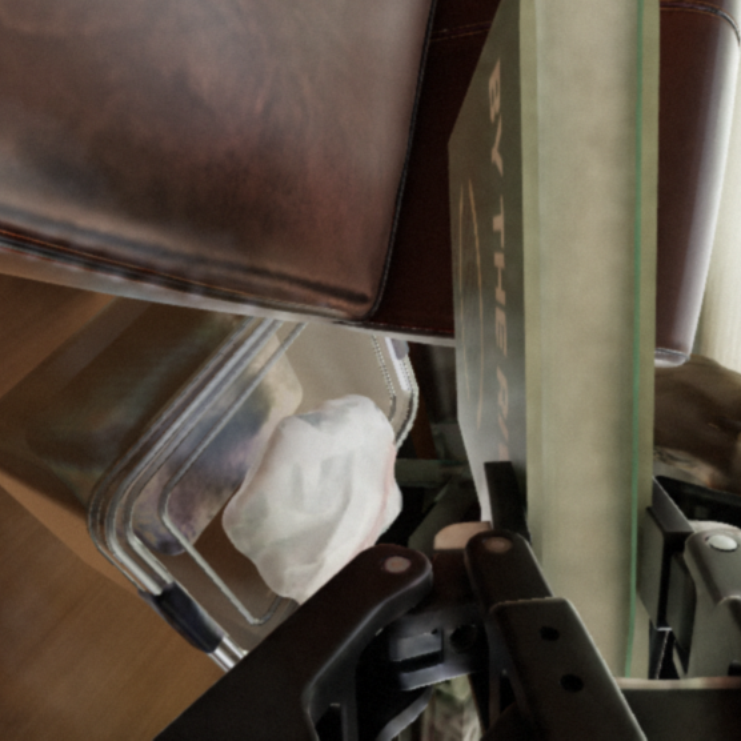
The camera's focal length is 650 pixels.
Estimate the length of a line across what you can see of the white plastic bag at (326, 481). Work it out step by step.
Physical size ≈ 20.3 cm
Opposite edges: (242, 553), (391, 428)
Size in pixels = √((391 - 242)² + (553 - 428)²) = 194 px
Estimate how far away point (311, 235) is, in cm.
37.9
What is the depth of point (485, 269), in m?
0.197
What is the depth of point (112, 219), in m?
0.270
